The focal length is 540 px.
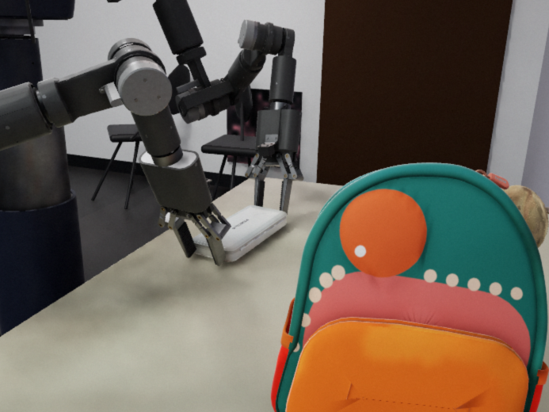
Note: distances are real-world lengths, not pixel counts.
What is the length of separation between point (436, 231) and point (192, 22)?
1.01m

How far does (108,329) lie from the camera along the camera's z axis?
0.68m

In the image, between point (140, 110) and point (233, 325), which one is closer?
point (140, 110)

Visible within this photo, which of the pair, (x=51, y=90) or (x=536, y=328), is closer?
(x=536, y=328)

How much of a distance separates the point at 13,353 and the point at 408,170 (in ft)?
1.63

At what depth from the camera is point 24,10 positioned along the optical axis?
91.9cm

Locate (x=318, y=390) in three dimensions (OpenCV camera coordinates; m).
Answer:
(0.037, 0.155, 0.452)

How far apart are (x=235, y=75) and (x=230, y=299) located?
0.62 metres

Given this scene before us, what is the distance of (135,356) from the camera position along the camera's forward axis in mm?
631

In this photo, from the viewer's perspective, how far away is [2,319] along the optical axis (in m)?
1.12

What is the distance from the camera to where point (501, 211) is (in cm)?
44.5

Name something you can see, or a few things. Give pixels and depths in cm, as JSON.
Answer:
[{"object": "white box", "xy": [258, 229], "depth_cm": 94.0}]

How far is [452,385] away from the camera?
434 millimetres

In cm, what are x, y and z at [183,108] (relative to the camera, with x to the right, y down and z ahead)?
(-21.9, -23.4, 130.1)

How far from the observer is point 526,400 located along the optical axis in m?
0.46

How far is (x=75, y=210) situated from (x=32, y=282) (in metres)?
0.16

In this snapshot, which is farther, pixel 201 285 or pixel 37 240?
pixel 37 240

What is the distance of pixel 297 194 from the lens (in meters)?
1.23
